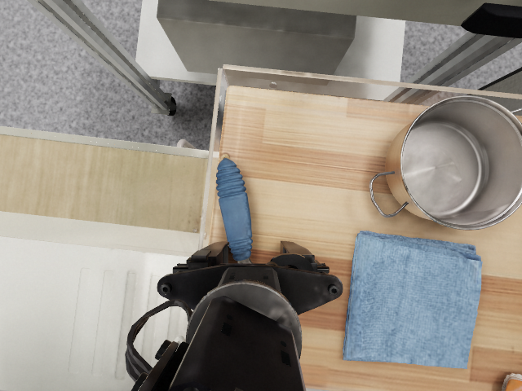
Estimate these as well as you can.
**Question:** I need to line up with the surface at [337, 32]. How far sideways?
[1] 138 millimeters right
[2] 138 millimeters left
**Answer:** 1

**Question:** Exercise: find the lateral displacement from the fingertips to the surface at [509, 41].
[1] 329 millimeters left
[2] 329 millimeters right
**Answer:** 2

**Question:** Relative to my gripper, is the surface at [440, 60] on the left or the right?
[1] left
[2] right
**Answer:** 2

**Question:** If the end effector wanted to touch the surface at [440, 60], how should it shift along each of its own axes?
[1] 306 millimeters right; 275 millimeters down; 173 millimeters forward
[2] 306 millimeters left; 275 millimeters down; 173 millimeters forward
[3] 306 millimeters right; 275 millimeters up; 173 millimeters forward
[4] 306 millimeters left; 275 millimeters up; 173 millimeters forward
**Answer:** 3

